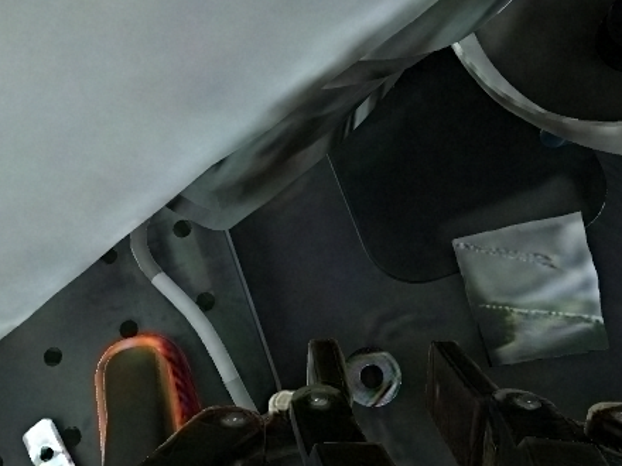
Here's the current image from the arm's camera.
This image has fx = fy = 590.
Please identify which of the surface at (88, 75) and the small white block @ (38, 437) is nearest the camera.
surface at (88, 75)
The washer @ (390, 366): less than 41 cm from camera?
Yes
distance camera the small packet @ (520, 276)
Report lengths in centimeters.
18.7
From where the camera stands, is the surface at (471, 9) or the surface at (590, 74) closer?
surface at (471, 9)
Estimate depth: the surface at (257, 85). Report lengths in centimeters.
4.1
